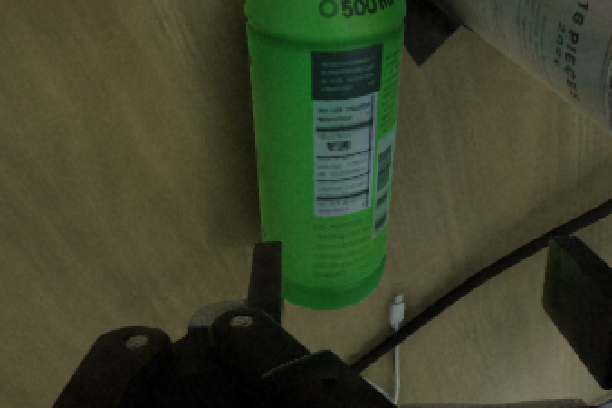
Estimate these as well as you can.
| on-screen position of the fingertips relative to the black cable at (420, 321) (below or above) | above |
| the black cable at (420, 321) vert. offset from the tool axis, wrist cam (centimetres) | down: 15.8 |
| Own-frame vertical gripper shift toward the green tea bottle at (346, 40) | up |
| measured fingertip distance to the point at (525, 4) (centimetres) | 10.4 |
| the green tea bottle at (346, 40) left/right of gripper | left |
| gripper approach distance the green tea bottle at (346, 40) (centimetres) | 8.2 |
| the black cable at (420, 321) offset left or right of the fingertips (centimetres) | right: 5.3 |
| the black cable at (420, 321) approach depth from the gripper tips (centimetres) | 22.1 |
